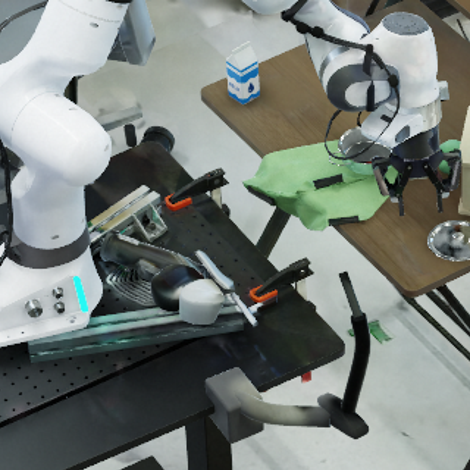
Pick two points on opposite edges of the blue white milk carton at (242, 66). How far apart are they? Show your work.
Actual size ≈ 10.4 cm
Opposite edges: (241, 45), (244, 104)
Size in the image = √((244 - 241)² + (104 - 45)²) = 59 px
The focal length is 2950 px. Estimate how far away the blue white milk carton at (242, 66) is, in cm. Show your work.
Depth = focal length × actual size / size in the image = 2950 × 10.4 / 59 = 520.0 cm
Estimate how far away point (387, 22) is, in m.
4.439
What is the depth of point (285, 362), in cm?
449.2
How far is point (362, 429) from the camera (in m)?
4.332
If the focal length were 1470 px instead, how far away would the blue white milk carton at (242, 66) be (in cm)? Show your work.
Depth = focal length × actual size / size in the image = 1470 × 10.4 / 59 = 259.1 cm
